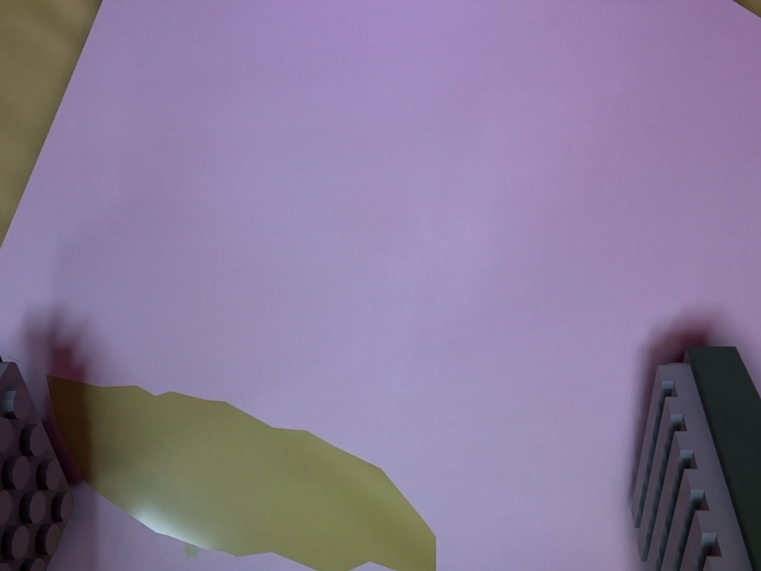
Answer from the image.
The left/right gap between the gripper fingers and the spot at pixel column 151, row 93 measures 2.0 centimetres to the left.
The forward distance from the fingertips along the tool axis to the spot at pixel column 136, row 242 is 1.2 centimetres.
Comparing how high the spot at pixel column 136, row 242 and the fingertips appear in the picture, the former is higher.
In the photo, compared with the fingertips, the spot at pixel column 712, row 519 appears lower.
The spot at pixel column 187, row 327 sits 2.1 centimetres from the gripper's fingertips.
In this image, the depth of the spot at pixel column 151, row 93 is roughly 8.7 centimetres.
